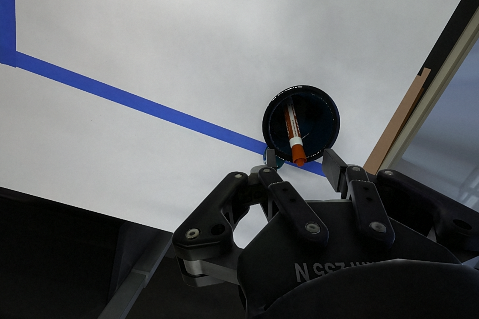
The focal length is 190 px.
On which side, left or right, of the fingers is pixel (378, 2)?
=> right
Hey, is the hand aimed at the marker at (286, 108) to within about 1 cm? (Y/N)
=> N
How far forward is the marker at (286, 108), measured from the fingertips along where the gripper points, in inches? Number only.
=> 5.4
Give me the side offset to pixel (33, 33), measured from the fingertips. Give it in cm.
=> left: 37.4
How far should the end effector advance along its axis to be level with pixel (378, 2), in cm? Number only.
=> 19.9
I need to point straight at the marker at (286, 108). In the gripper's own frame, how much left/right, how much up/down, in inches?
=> right: 0.2, up: 0.8
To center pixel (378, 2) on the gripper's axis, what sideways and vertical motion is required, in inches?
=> right: 5.7, up: 6.5
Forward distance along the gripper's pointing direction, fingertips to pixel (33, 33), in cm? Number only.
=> 18.5
